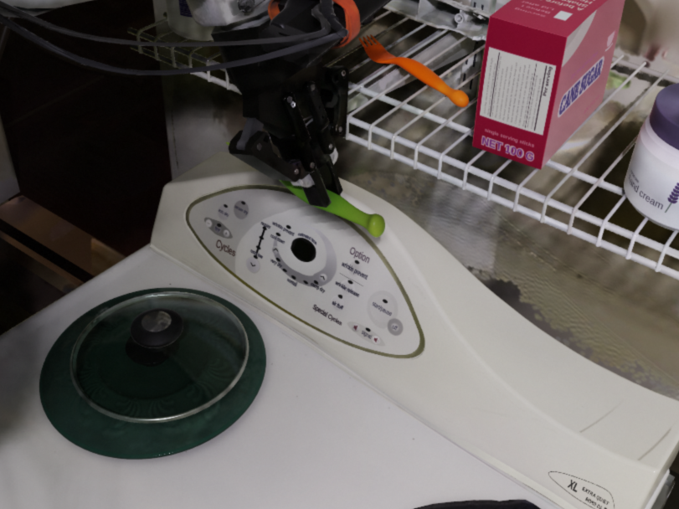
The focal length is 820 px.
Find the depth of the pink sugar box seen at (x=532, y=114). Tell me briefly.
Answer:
It's about 67.1 cm away.
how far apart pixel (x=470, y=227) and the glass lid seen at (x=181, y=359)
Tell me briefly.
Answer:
48.8 cm
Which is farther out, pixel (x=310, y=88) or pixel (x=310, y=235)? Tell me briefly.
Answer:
Pixel (x=310, y=235) is the more distant one.
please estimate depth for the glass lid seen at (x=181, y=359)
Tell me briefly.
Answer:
Maybe 87.4 cm.
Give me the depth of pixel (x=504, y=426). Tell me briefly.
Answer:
82.2 cm from the camera.
